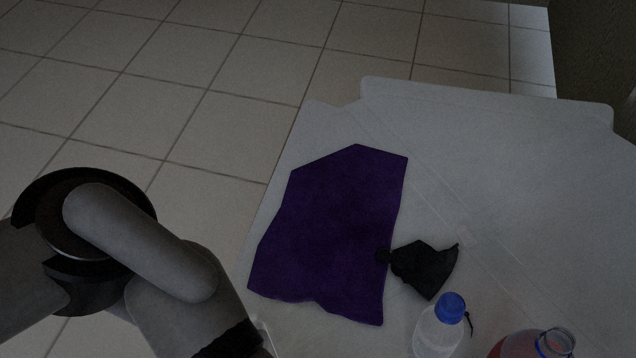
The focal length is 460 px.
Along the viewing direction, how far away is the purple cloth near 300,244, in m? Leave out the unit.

0.819

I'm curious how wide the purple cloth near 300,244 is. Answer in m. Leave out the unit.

0.214

